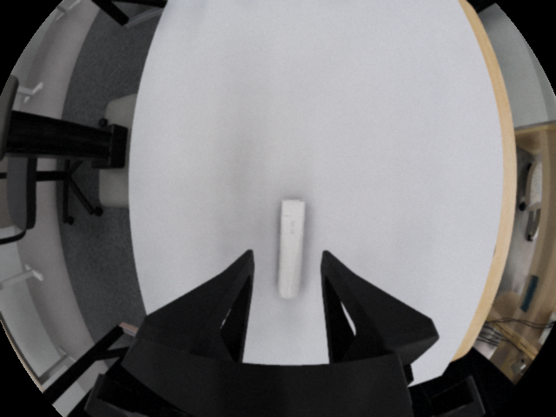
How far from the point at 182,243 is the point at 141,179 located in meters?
0.085

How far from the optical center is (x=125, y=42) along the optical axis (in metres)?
0.729

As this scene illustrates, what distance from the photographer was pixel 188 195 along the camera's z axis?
7.44 inches

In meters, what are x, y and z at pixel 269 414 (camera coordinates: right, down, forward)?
(-0.002, 0.042, 0.027)

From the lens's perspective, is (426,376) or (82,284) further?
(82,284)

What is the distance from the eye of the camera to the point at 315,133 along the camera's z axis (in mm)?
178

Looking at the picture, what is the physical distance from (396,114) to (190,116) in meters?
0.208

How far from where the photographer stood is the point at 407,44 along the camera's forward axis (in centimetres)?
15.8

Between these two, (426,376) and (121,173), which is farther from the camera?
(121,173)

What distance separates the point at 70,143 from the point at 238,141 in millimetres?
604

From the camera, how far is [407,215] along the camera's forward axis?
183 millimetres

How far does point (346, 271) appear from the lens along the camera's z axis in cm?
8.2

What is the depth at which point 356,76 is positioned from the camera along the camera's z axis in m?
0.168

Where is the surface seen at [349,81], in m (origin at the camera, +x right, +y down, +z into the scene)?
(0.071, -0.126, 0.169)

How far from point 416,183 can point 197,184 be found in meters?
0.220

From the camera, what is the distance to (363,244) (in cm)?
18.8

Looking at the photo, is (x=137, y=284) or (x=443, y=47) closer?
(x=443, y=47)
